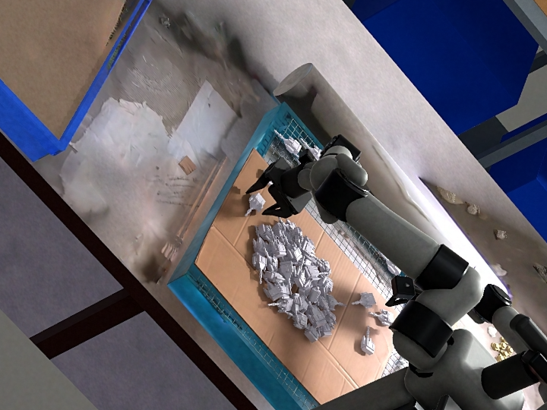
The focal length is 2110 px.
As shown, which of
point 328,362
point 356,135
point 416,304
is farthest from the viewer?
point 356,135

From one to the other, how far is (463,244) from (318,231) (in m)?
0.45

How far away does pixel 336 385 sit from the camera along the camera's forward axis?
164.31 inches

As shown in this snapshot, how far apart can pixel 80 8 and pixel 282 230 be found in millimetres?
597

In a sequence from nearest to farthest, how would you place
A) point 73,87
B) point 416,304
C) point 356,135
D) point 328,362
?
point 416,304 → point 73,87 → point 328,362 → point 356,135

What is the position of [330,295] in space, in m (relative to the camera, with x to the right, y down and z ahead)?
(0.115, 0.182, 4.246)

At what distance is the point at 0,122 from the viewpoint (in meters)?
3.83

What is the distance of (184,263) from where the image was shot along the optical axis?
403.2 centimetres

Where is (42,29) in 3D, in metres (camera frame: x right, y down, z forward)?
(-0.429, -0.327, 3.932)

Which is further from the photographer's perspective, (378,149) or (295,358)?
(378,149)

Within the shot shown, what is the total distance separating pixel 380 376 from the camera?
4.29 meters

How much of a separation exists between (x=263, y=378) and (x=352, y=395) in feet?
0.85

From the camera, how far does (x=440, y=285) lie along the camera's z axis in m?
3.69

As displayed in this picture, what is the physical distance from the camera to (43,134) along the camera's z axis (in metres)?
3.81

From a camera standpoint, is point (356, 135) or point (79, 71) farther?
point (356, 135)

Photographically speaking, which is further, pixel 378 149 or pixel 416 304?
pixel 378 149

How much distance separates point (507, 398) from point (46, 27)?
1.09 meters

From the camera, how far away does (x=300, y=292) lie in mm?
4181

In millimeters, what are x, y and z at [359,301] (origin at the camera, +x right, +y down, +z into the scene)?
(177, 198, 4325)

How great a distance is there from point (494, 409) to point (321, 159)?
1.782 ft

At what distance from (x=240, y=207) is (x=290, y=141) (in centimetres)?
25.7

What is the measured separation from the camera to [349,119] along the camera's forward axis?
176.73 inches

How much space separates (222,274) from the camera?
404.1cm
